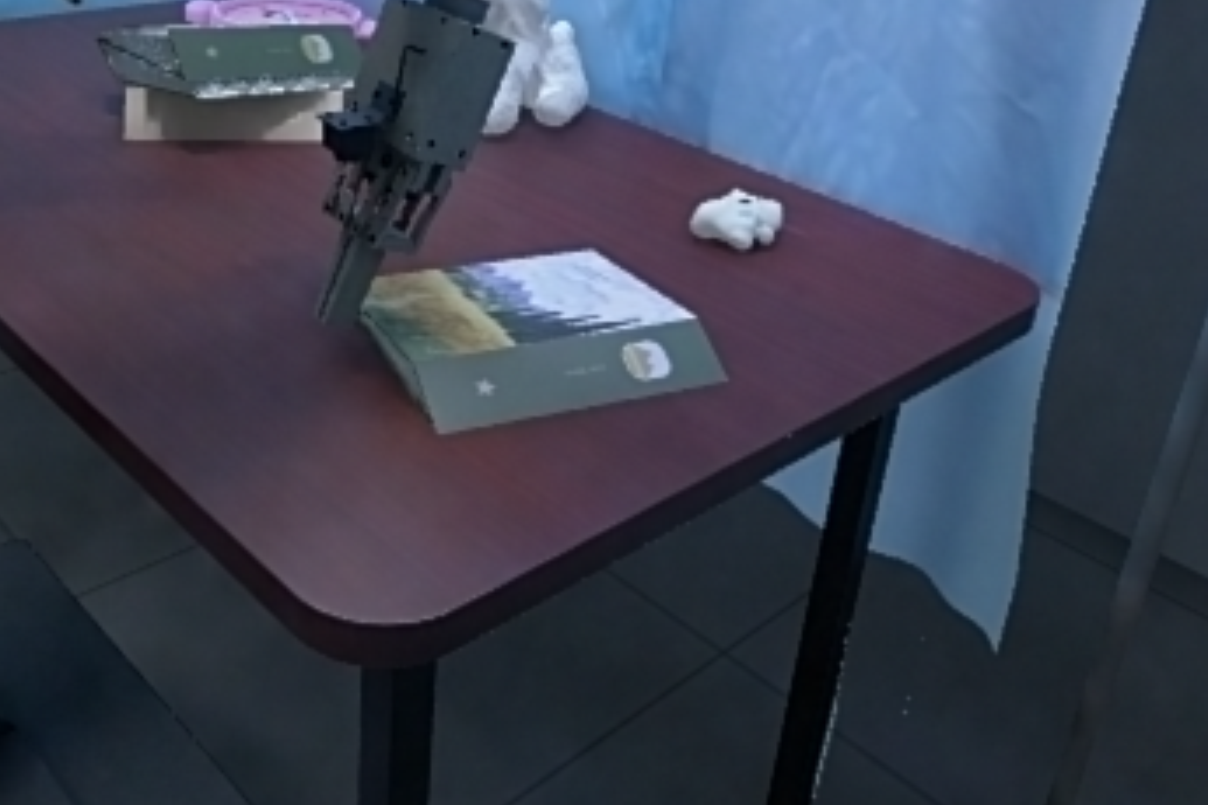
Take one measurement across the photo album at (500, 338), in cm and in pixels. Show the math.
Physical size: about 18.9 cm
Edges: (385, 360), (679, 306)
Size in the image = sqrt((679 - 385)^2 + (360 - 306)^2) = 299 px
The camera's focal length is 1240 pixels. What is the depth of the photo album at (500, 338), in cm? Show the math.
Distance from the camera = focal length * physical size / size in the image = 1240 * 18.9 / 299 = 78.4 cm
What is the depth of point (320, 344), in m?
0.75
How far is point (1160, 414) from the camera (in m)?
1.83
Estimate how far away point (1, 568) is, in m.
1.19
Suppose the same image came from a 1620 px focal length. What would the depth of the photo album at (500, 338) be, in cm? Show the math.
Distance from the camera = focal length * physical size / size in the image = 1620 * 18.9 / 299 = 102.4 cm
